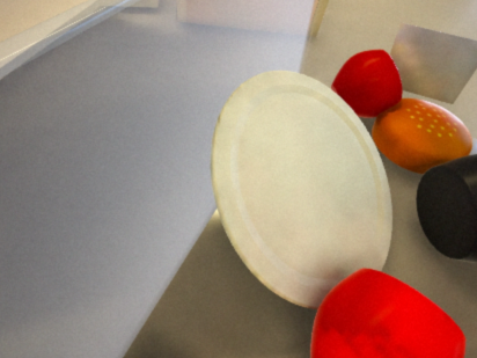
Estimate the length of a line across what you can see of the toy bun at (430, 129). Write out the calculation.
True size ≈ 5.2 cm
Edge pixels: (388, 157), (453, 114)
Apparent size = √((453 - 388)² + (157 - 114)²) = 78 px
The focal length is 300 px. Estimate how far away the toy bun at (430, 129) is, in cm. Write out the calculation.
Depth = focal length · true size / apparent size = 300 · 5.2 / 78 = 20.0 cm
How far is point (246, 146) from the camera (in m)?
0.128
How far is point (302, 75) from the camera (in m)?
0.158
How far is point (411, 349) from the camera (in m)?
0.090
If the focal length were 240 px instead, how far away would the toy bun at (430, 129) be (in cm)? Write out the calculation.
Depth = focal length · true size / apparent size = 240 · 5.2 / 78 = 16.0 cm
